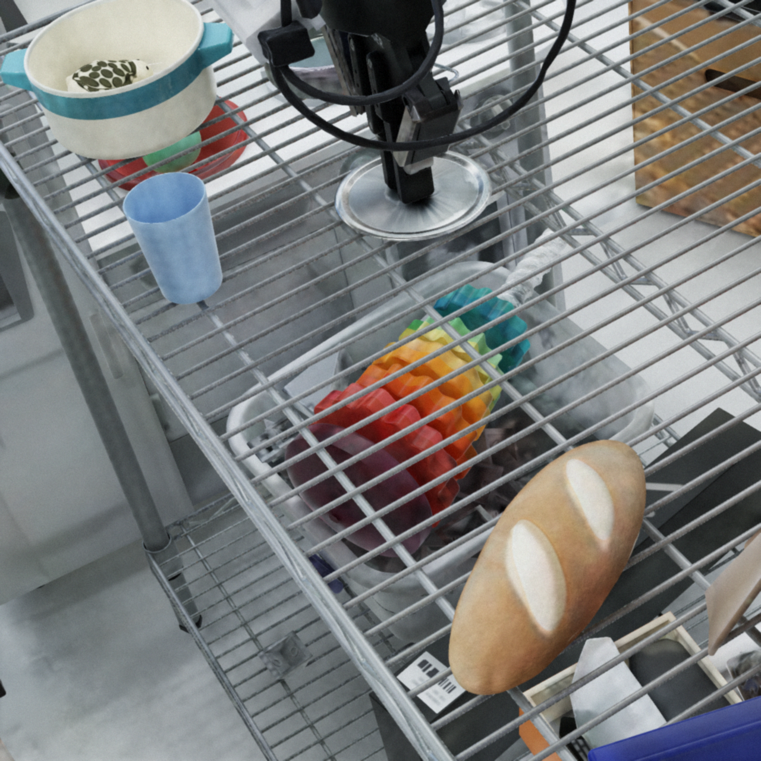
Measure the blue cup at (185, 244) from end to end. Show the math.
Physical size ≈ 7.7 cm
Endpoints: (153, 176), (210, 296)
Size in pixels = √((210 - 153)² + (296 - 176)²) = 133 px
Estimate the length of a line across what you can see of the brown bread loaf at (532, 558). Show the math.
Physical size ≈ 5.8 cm
Endpoints: (491, 532), (602, 603)
Size in pixels = √((602 - 491)² + (603 - 532)²) = 132 px
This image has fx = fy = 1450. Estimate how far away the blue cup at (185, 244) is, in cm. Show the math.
Depth = focal length · physical size / size in pixels = 1450 · 7.7 / 133 = 83.9 cm
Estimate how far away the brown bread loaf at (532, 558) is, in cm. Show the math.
Depth = focal length · physical size / size in pixels = 1450 · 5.8 / 132 = 63.7 cm
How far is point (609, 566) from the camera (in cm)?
63.2
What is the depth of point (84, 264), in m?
0.903
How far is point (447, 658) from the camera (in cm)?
121.5
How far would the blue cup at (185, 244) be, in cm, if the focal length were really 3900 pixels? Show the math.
Depth = focal length · physical size / size in pixels = 3900 · 7.7 / 133 = 225.8 cm
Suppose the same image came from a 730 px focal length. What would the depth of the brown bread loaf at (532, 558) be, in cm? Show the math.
Depth = focal length · physical size / size in pixels = 730 · 5.8 / 132 = 32.1 cm
